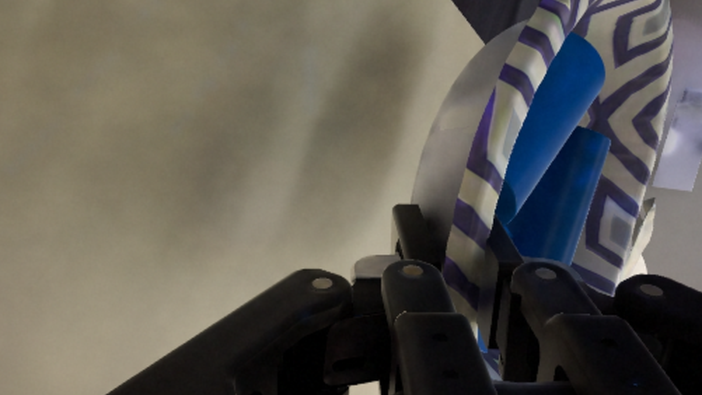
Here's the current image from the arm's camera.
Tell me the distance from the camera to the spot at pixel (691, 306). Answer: That's 12.0 cm.
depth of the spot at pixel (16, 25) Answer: About 13.3 cm from the camera.
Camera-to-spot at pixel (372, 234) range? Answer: Approximately 26.6 cm.
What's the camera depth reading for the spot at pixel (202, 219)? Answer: About 18.9 cm from the camera.
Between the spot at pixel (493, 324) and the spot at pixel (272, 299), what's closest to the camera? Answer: The spot at pixel (272, 299) is the nearer one.
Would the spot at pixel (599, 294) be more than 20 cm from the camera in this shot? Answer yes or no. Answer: No.
